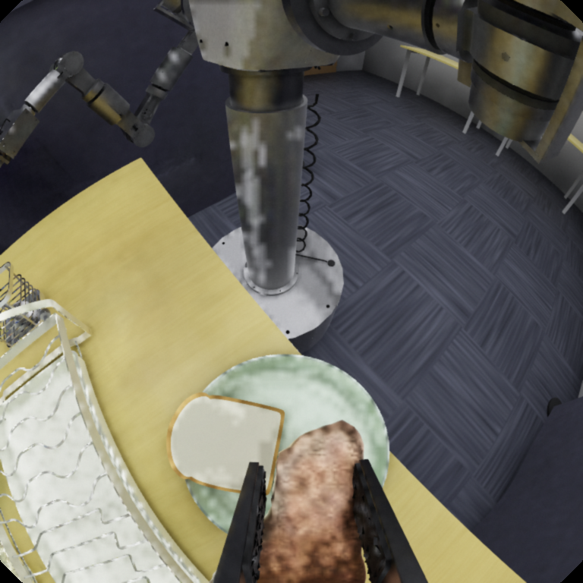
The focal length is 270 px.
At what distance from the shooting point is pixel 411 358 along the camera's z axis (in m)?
1.078

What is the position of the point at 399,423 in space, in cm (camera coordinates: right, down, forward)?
(42.9, 52.2, 93.9)

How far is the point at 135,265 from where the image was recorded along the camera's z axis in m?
0.376

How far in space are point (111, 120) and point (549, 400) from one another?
85.00 inches

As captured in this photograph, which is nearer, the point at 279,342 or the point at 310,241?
the point at 279,342

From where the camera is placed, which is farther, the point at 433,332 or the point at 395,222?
the point at 395,222

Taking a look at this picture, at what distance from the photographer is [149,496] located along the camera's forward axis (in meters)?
0.220

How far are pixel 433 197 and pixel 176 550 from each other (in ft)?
6.767

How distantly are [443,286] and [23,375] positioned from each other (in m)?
1.578

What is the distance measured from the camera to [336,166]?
174.4 centimetres

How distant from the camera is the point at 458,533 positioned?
0.197 meters

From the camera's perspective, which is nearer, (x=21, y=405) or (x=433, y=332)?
(x=21, y=405)

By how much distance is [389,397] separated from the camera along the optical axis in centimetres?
99.4

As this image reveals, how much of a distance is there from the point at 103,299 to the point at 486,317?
5.135ft

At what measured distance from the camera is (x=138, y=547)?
176 millimetres

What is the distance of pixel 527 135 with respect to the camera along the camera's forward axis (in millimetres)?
146

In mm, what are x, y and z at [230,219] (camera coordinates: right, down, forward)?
(-336, -399, 1444)
